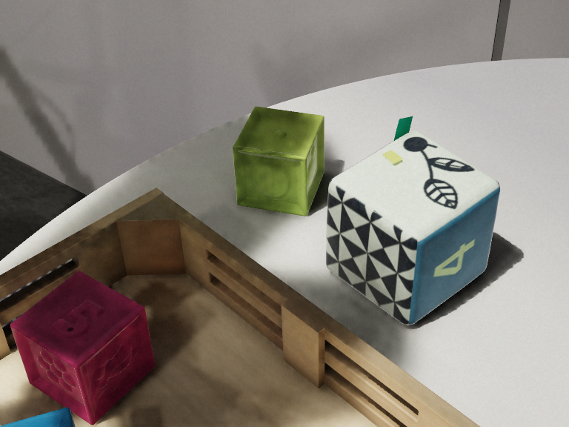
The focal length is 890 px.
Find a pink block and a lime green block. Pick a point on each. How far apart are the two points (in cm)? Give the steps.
Pink block: at (101, 352), depth ≈ 49.1 cm
Lime green block: at (290, 167), depth ≈ 62.5 cm
Gap in the image plane ≈ 15.1 cm
Depth gap = 62.5 − 49.1 = 13.4 cm
Distance = √(gap in the image plane² + depth gap²) = √(15.1² + 13.4²) = 20.2 cm
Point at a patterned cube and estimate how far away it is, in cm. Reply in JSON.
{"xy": [398, 236], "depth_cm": 52.0}
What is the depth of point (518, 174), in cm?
67.7
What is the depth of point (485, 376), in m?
0.53
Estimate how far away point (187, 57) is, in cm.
138.4
